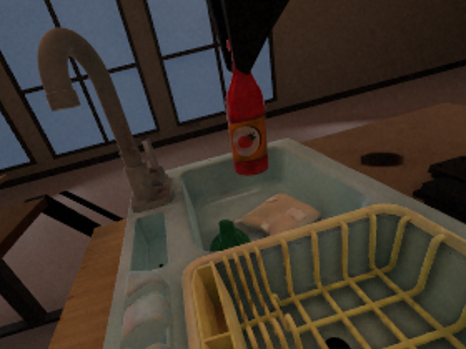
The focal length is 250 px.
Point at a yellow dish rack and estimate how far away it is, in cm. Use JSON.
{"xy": [202, 283], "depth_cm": 19.2}
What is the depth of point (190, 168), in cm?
38.9
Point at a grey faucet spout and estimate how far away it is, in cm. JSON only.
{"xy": [148, 181], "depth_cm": 29.4}
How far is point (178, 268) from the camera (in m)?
0.202
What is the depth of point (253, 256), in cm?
20.2
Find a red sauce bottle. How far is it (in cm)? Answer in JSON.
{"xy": [250, 115], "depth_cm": 20.0}
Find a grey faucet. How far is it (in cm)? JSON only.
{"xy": [162, 195], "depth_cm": 30.7}
